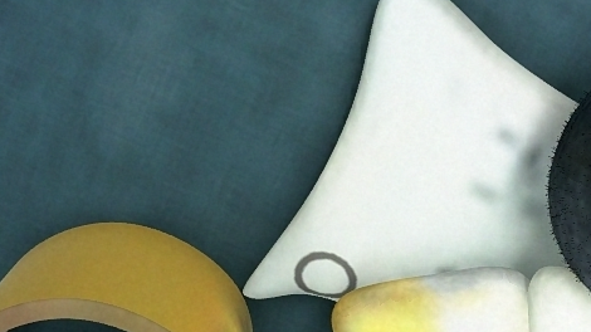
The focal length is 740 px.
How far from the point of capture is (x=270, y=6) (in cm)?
22.9

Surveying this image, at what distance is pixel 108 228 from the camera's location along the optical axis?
240 millimetres

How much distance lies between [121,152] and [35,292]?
2.35 inches

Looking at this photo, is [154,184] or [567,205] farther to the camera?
[154,184]

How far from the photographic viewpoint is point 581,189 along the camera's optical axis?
0.168m

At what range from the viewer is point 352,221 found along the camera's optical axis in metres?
0.222

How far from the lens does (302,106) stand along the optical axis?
0.772ft

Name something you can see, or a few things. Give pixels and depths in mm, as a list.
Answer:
- yellow tape roll (179, 291): 213 mm

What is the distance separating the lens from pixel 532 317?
0.647 feet

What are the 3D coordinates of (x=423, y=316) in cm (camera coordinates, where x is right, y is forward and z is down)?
(3.5, 20.2, 4.2)

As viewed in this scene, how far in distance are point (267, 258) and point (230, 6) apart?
0.258 feet

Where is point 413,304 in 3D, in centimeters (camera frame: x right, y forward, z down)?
(3.3, 20.3, 3.9)

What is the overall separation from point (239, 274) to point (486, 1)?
118 mm

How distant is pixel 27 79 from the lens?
9.27 inches

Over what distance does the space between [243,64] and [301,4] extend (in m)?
0.026

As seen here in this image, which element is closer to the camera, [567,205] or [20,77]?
[567,205]

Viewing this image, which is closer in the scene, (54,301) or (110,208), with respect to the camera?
(54,301)

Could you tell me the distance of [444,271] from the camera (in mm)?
222
